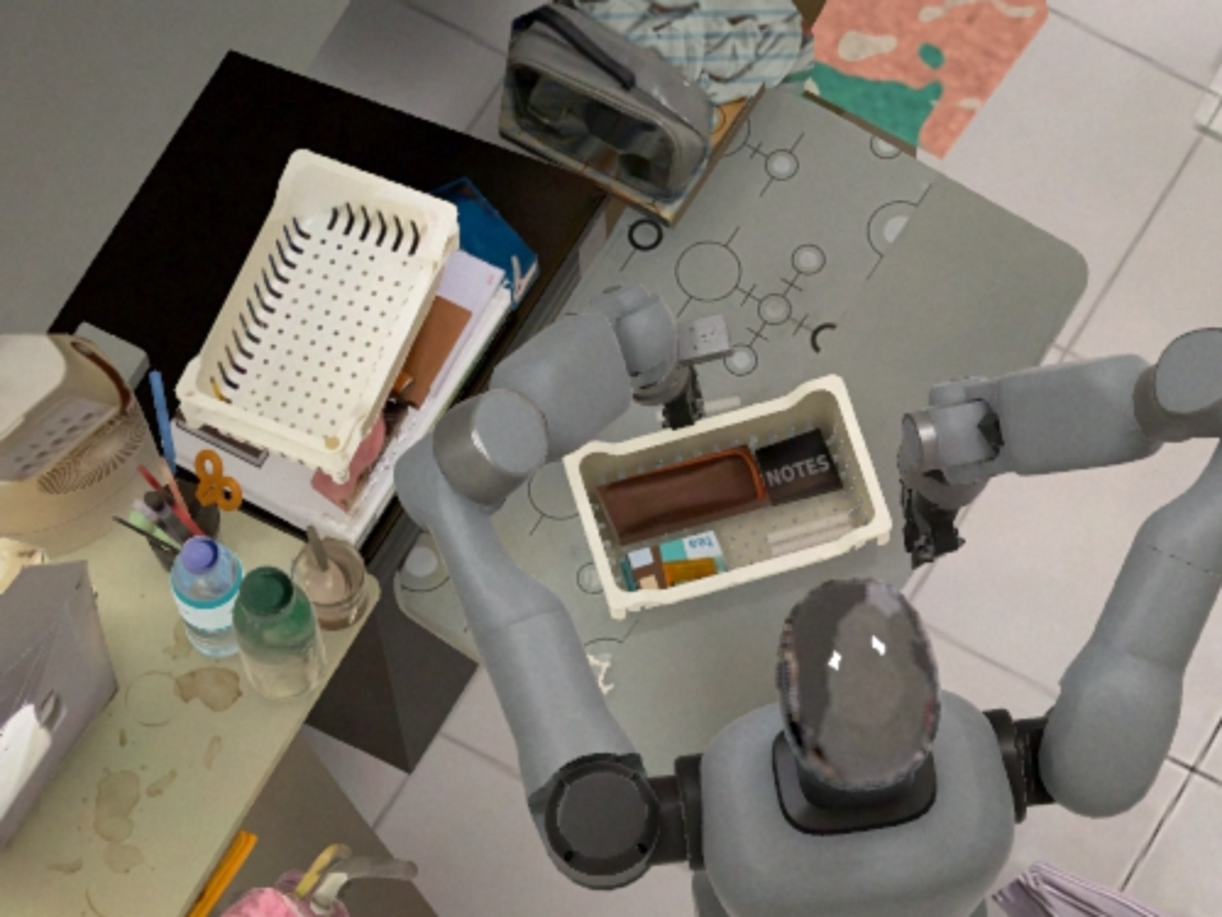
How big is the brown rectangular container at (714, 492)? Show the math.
Physical span: about 16.6 cm
Edge pixels: (606, 518), (759, 474)
Span in pixels = sqrt((759 - 606)^2 + (518 - 474)^2) = 159 px
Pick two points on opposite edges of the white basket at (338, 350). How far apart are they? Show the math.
Physical span: about 18.4 cm
Edge pixels: (242, 270), (400, 347)
Span in pixels = sqrt((400 - 242)^2 + (347 - 270)^2) = 176 px
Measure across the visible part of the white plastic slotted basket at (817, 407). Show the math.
Physical span: about 30.3 cm
Edge pixels: (586, 535), (869, 455)
Span in pixels = sqrt((869 - 586)^2 + (535 - 455)^2) = 294 px
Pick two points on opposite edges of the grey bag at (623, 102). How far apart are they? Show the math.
Physical span: about 26.4 cm
Edge pixels: (509, 39), (715, 154)
Span in pixels = sqrt((715 - 509)^2 + (154 - 39)^2) = 236 px
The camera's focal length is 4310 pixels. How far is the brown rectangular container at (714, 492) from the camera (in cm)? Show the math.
Depth = focal length * physical span / span in pixels = 4310 * 16.6 / 159 = 450.0 cm
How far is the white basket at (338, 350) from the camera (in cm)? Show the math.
Depth = focal length * physical span / span in pixels = 4310 * 18.4 / 176 = 450.6 cm
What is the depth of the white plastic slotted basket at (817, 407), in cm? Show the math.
Depth = focal length * physical span / span in pixels = 4310 * 30.3 / 294 = 444.2 cm
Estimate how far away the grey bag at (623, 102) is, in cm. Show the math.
Depth = focal length * physical span / span in pixels = 4310 * 26.4 / 236 = 482.1 cm
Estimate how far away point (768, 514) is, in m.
4.506
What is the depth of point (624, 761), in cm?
379.4
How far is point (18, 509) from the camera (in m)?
4.312
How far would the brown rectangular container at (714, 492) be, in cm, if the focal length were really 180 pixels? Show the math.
Depth = focal length * physical span / span in pixels = 180 * 16.6 / 159 = 18.8 cm
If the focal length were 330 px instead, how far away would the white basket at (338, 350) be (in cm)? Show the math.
Depth = focal length * physical span / span in pixels = 330 * 18.4 / 176 = 34.5 cm
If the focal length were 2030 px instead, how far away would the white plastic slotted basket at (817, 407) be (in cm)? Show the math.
Depth = focal length * physical span / span in pixels = 2030 * 30.3 / 294 = 209.2 cm
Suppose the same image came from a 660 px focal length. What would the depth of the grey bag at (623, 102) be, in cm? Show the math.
Depth = focal length * physical span / span in pixels = 660 * 26.4 / 236 = 73.8 cm
